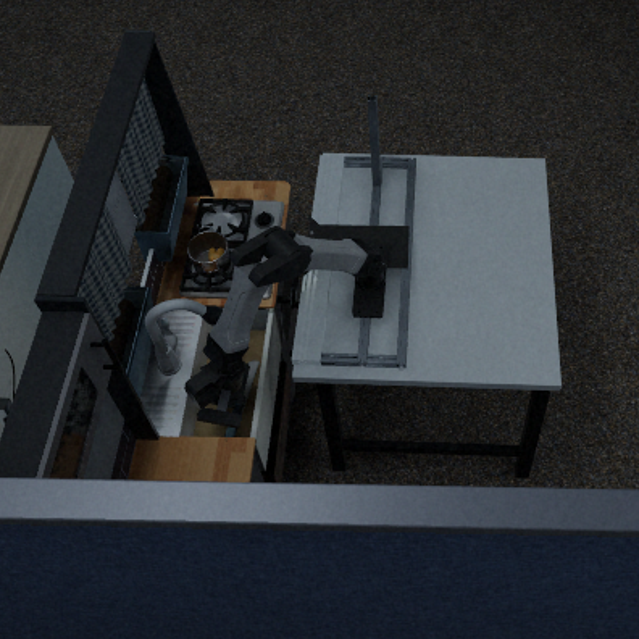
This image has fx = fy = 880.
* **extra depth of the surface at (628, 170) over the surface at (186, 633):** 1.49 meters
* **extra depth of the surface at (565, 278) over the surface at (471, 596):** 1.52 meters
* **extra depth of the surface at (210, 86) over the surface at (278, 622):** 1.96 meters
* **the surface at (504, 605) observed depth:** 1.16 meters
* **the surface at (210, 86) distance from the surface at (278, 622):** 2.37 meters
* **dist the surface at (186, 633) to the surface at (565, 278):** 1.70 meters
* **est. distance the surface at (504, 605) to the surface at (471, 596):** 0.06 meters
